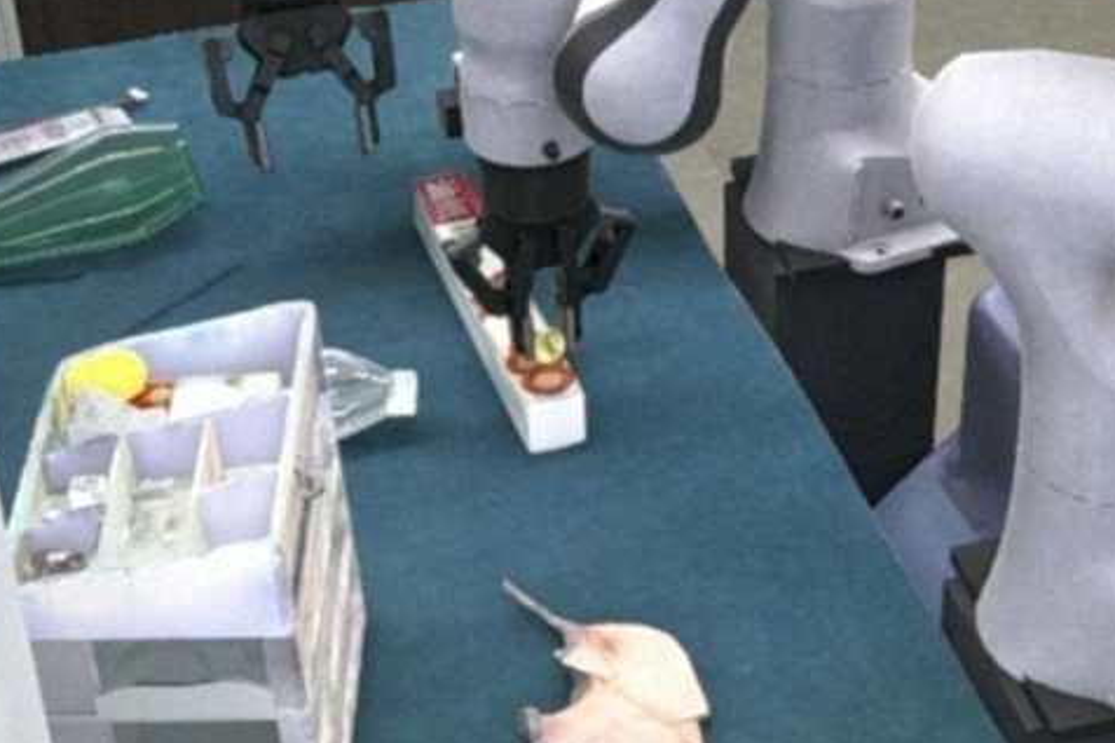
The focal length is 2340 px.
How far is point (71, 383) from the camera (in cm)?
131.1
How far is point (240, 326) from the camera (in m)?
1.337
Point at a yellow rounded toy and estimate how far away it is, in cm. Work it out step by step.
Position in the image: (132, 373)
Endpoints: (65, 375), (147, 375)
Size in the image = 147 − 65 = 82 px
Real size ≈ 4.5 cm
Distance from the camera = focal length × real size ÷ size in the image = 2340 × 4.5 ÷ 82 = 128.4 cm
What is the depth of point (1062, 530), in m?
1.359
